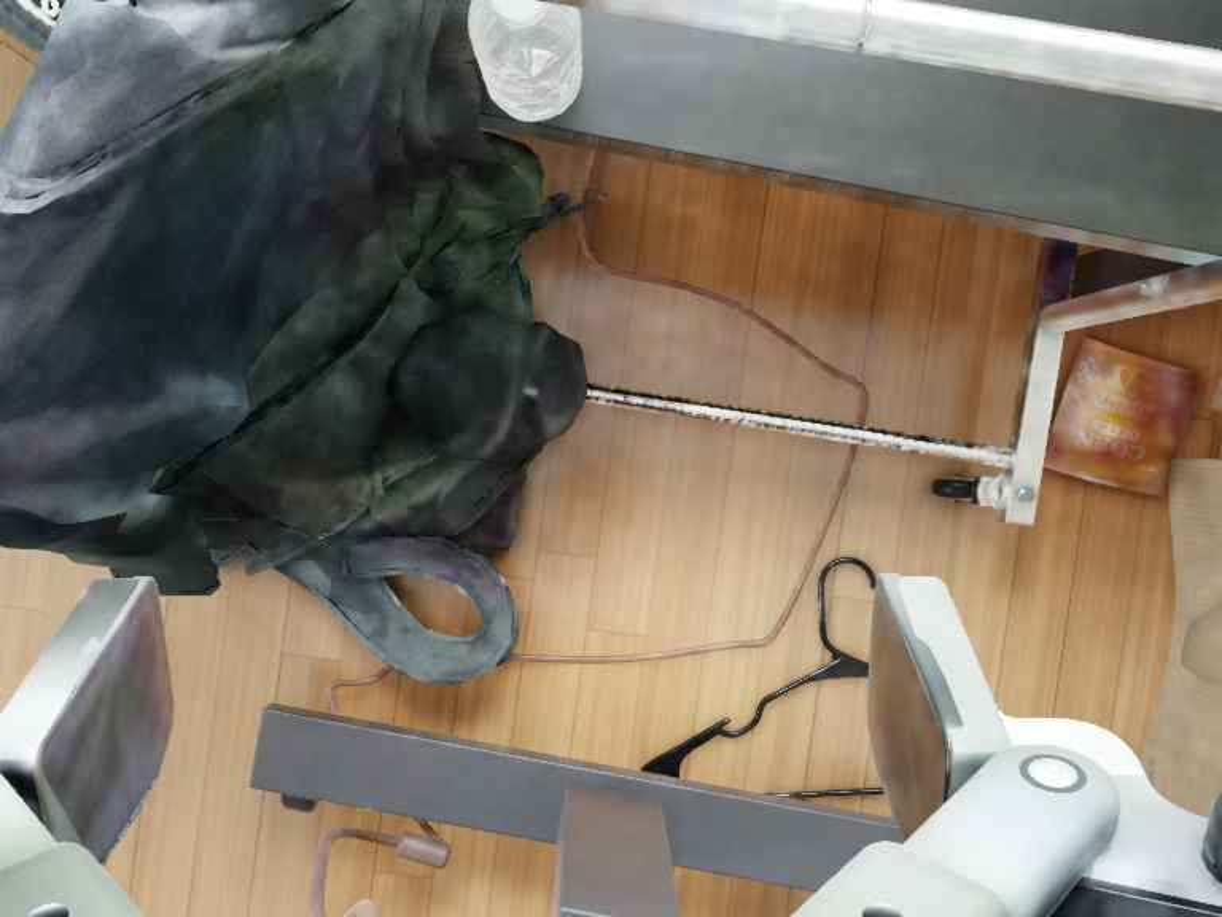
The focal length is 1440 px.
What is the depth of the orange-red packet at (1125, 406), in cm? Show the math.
Actual size: about 12.7 cm
Edge pixels: (1100, 483), (1143, 356)
Size in pixels = sqrt((1143 - 1100)^2 + (483 - 356)^2) = 134 px
Depth = focal length * actual size / size in pixels = 1440 * 12.7 / 134 = 136.5 cm
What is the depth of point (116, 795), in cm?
15.6
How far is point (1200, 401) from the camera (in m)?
1.376
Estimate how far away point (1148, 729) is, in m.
1.362
